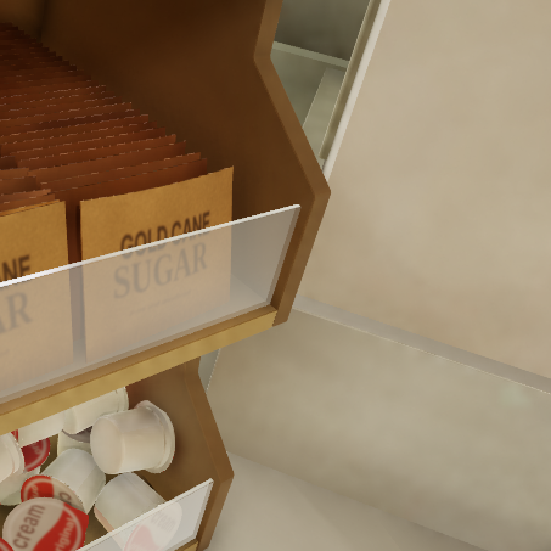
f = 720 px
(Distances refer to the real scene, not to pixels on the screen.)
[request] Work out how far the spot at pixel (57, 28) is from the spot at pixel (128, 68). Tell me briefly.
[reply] Looks like 5.5 cm.
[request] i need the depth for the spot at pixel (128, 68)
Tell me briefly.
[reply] It's about 28.3 cm away.
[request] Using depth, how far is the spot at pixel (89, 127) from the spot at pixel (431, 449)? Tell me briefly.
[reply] Roughly 22.9 cm.
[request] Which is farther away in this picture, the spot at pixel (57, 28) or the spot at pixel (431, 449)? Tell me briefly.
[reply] Probably the spot at pixel (431, 449).
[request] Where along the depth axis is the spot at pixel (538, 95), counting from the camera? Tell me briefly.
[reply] Close to 29.1 cm.
